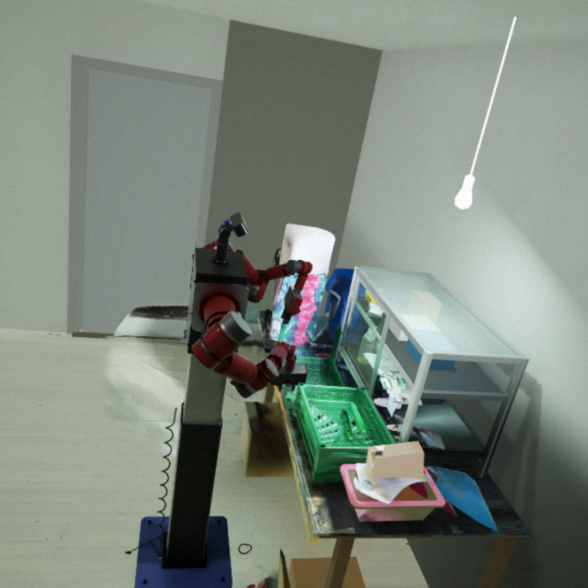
The depth of the brown cardboard box seen at <407, 463> is 6 feet.
The brown cardboard box seen at <407, 463> lies at a distance from the spot at pixel <197, 377> of about 3 feet.
Of the glass cabinet seen at <365, 305> and the green tray seen at <344, 450>, the lower depth value goes to the green tray.
The distance separating the blue pointed sheet seen at <466, 487> and the glass cabinet seen at <365, 305> is roughly 3 feet.
